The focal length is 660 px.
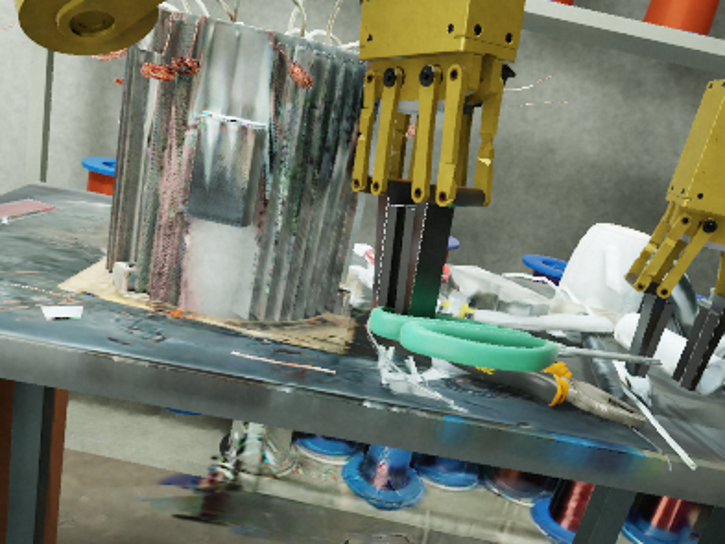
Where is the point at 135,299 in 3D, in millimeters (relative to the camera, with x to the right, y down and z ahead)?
(-192, 24, 551)

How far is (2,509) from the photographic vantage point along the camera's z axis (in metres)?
0.975

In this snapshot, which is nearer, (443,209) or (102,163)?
(443,209)

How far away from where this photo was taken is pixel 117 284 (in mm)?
556

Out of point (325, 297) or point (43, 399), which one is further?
point (43, 399)

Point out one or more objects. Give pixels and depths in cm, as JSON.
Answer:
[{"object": "large grey ribbed block", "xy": [214, 235], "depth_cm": 53.1}, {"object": "brown cardboard sheet", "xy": [318, 327], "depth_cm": 58.4}, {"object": "green handled scissors", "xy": [432, 340], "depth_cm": 31.7}]

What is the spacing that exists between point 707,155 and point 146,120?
43.6 centimetres

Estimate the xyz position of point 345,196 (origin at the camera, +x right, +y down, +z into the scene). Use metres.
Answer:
(-0.015, -0.063, 0.561)

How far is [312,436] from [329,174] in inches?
62.11

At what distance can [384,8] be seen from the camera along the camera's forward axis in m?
0.365

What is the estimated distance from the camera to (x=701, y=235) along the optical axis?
0.525m

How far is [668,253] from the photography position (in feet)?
1.743

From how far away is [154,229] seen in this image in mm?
542

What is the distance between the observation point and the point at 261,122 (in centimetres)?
50.9

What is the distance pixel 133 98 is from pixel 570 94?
2113mm

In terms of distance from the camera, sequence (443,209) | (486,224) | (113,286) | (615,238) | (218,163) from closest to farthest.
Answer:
(443,209), (218,163), (113,286), (615,238), (486,224)

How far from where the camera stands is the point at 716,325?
54.6 centimetres

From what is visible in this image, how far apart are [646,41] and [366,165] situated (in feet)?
5.171
